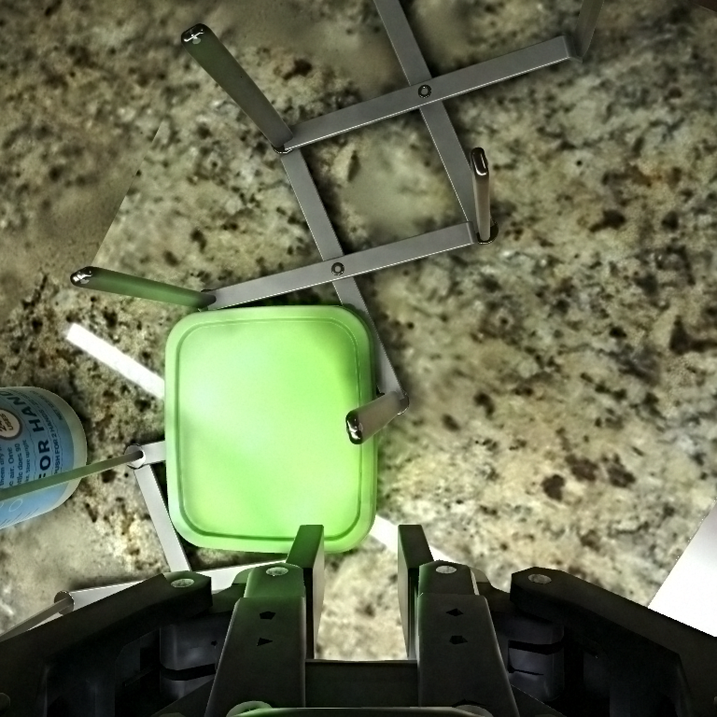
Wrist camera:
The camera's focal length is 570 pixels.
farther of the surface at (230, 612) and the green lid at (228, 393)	the green lid at (228, 393)
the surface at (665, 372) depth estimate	23.9 cm
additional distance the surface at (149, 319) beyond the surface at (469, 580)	17.3 cm
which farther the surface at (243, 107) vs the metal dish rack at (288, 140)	the metal dish rack at (288, 140)
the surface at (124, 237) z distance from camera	29.1 cm
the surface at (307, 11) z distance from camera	27.1 cm
